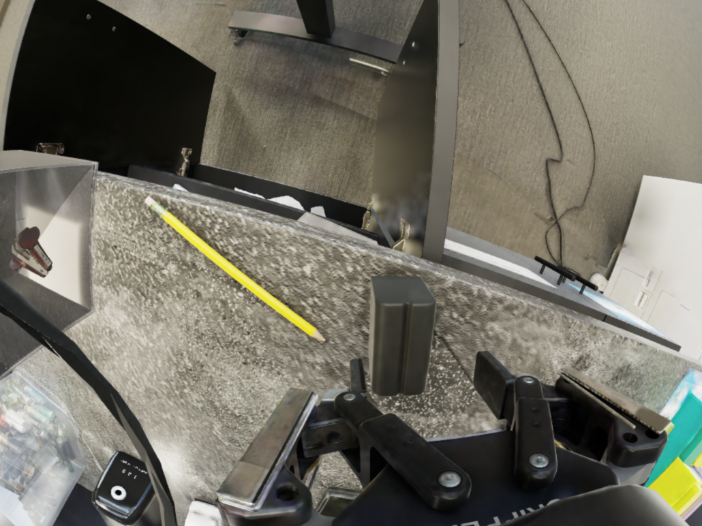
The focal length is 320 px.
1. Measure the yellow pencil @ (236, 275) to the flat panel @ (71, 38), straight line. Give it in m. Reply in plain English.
A straight line from the yellow pencil @ (236, 275) to the flat panel @ (71, 38) would be 0.522 meters long.
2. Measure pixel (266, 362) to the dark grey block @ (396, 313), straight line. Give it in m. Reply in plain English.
A straight line from pixel (266, 362) to the dark grey block @ (396, 313) would be 0.139 meters long.
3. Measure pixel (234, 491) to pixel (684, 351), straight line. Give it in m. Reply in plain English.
A straight line from pixel (234, 491) to pixel (684, 351) would be 1.303 meters long.
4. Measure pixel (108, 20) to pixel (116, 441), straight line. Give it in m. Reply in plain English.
A straight line from pixel (108, 20) to pixel (116, 441) would be 0.699 meters long.
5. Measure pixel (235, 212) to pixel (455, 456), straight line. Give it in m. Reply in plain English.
A straight line from pixel (235, 212) to pixel (455, 456) would be 0.214 meters long.
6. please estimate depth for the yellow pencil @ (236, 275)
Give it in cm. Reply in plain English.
In this image, the depth of the yellow pencil @ (236, 275) is roughly 23.3 centimeters.
